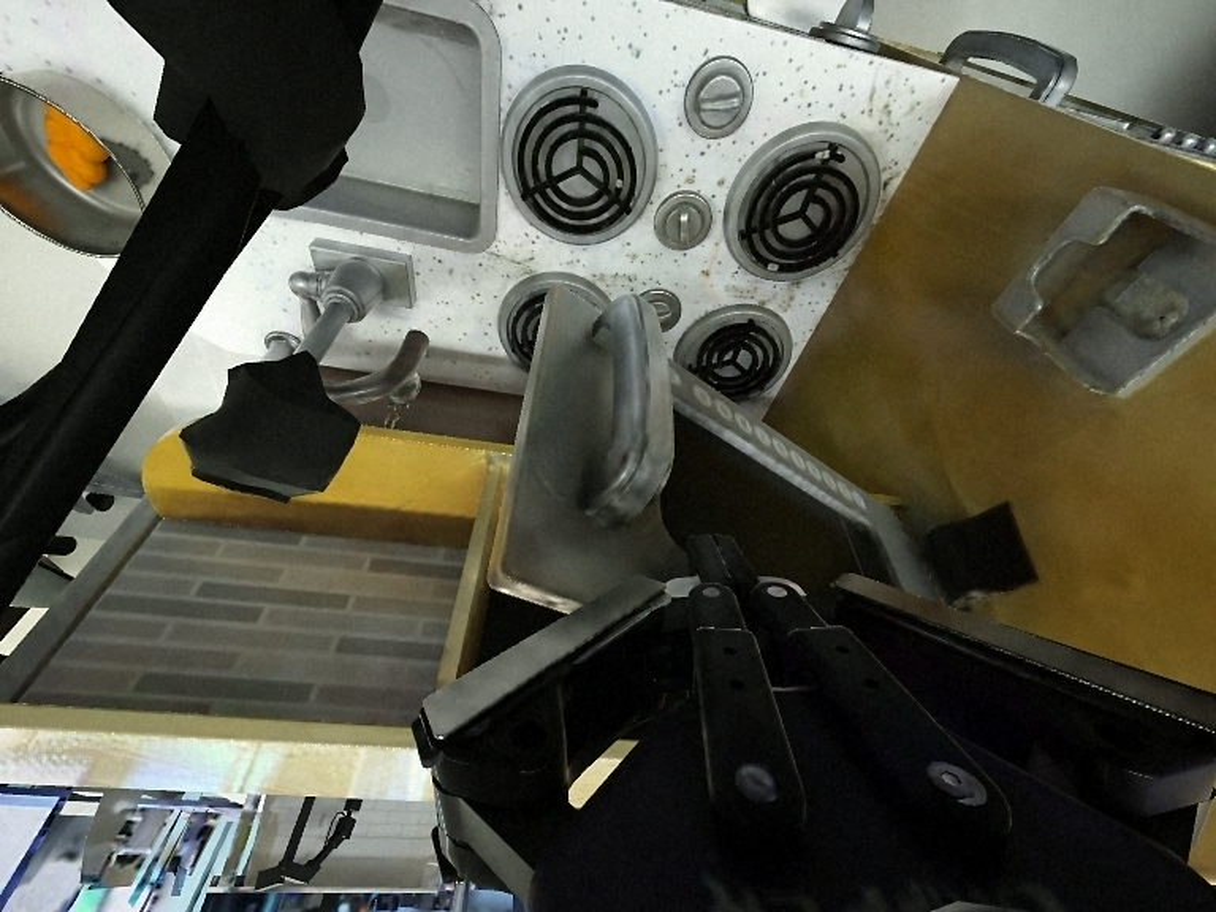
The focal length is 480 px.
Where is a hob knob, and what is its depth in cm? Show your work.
Location: (722, 106)
Edge pixels: (696, 100), (742, 100)
Apparent size = 742 − 696 = 46 px
Actual size ≈ 3.5 cm
Depth = focal length × actual size / apparent size = 480 × 3.5 / 46 = 36.5 cm
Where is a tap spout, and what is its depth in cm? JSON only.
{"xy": [374, 385], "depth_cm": 36.0}
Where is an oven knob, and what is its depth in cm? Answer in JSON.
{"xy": [862, 15], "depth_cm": 36.7}
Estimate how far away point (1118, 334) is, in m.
0.23
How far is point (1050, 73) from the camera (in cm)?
34.0
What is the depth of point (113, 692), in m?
0.31
